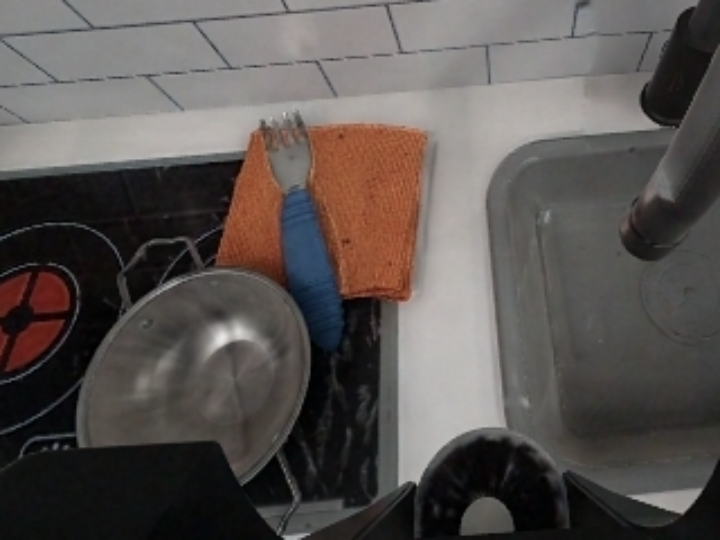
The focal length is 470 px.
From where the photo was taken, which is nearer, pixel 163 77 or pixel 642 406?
pixel 642 406

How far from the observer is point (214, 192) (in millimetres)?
305

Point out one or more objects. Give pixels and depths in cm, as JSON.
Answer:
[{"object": "round metal pan", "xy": [232, 329], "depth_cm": 27.4}, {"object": "blue-handled fork", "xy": [311, 277], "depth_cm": 25.2}, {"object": "orange cloth", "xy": [388, 163], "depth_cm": 26.7}]

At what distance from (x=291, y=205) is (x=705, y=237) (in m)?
0.267

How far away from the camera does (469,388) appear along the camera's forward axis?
0.236 m

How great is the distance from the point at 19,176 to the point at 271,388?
0.693ft

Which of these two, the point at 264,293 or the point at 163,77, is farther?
the point at 163,77

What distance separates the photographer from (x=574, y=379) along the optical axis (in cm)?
27.8

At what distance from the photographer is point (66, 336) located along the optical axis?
30.3cm

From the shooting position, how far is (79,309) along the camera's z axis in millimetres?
306

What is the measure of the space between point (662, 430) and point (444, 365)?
13.9 cm

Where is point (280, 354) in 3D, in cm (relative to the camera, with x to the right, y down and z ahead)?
(-3.1, 3.7, 26.4)

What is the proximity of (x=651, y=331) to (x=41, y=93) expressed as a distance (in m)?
0.398

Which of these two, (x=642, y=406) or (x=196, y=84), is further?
(x=196, y=84)

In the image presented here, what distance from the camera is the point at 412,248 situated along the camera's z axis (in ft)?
0.833

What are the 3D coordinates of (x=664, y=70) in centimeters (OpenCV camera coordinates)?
(16.5, -10.7, 20.5)

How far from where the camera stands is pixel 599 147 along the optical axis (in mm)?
240

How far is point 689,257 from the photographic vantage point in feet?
0.883
